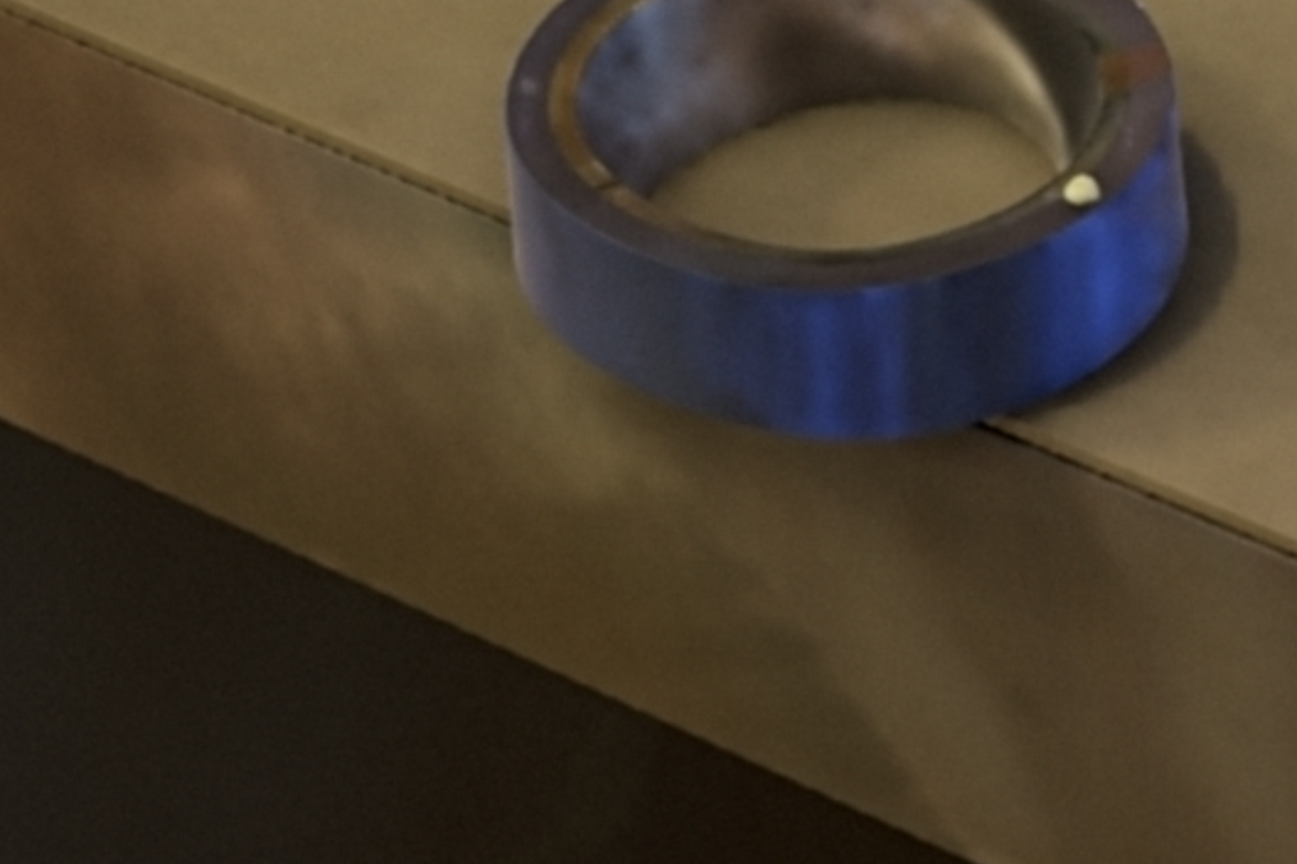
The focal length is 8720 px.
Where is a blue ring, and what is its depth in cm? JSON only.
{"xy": [653, 104], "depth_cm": 125.9}
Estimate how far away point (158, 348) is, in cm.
132.4
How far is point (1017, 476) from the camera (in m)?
1.217
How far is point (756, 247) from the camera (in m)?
1.204
